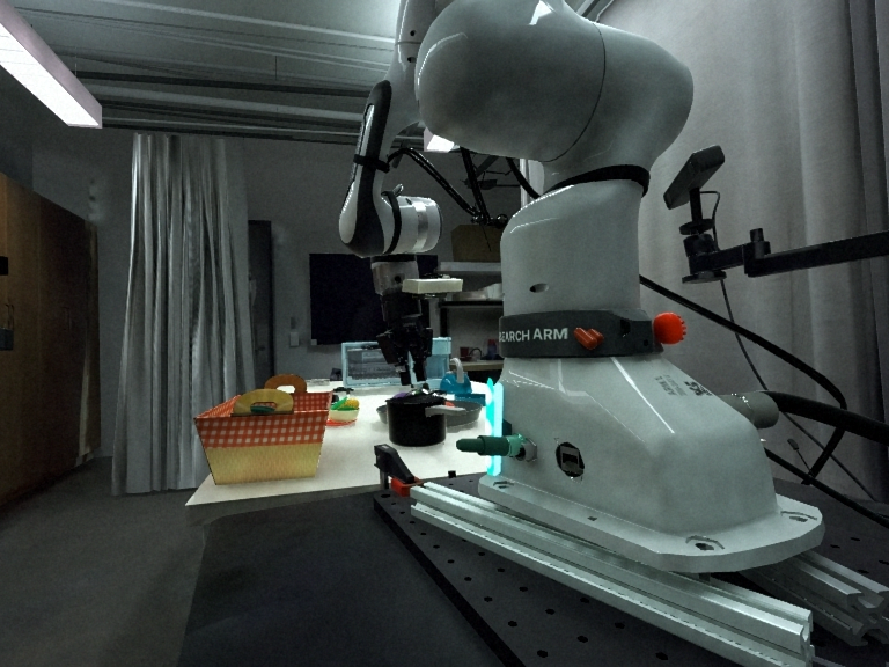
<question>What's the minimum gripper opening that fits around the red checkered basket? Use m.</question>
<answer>0.168 metres</answer>
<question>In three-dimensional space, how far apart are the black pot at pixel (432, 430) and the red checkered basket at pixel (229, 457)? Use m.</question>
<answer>0.337 metres</answer>
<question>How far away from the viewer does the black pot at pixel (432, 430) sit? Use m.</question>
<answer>0.769 metres</answer>
